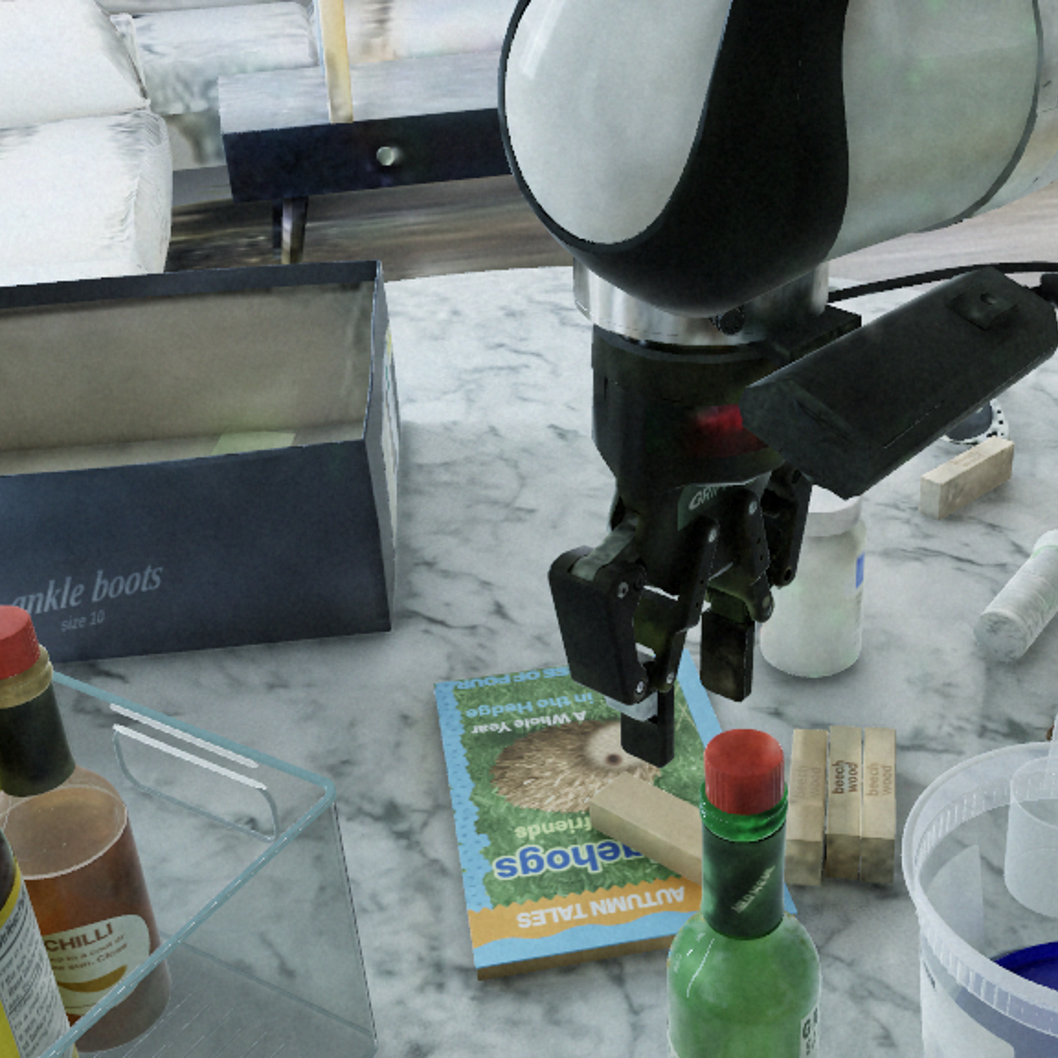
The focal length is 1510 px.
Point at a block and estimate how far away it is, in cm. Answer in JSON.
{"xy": [669, 831], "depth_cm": 63.5}
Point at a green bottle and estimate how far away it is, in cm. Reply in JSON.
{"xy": [719, 956], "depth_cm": 46.0}
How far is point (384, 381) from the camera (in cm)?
90.6
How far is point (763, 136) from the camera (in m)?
0.322
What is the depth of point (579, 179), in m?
0.345
